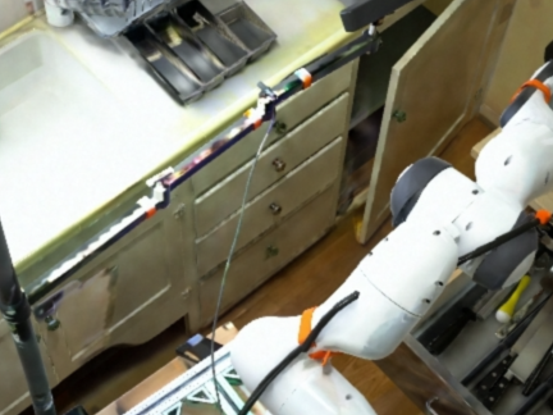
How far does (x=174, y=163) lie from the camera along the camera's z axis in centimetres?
204.2

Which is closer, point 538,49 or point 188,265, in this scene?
point 188,265

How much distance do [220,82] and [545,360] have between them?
2.735 feet

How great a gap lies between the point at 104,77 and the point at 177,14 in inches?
7.98

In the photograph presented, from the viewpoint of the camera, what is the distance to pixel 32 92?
2.31 meters

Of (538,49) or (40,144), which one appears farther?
(538,49)

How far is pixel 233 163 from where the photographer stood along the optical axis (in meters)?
2.26

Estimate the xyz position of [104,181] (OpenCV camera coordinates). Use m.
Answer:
(-0.364, -0.055, 2.203)

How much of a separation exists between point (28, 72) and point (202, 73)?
41.6 cm

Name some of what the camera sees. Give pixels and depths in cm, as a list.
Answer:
- fork (549, 283): 210.3 cm
- open cabinet door (423, 117): 272.9 cm

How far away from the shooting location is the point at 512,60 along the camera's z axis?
9.664ft

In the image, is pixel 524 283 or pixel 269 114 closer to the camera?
pixel 269 114

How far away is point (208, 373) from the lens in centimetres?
186.3

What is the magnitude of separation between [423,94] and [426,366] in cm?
94.1

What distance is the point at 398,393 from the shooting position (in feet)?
8.95

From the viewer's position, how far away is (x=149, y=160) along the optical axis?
2029mm

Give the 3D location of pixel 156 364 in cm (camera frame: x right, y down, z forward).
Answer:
(-31.5, 41.2, 274.8)

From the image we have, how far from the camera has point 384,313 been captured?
54.70 inches
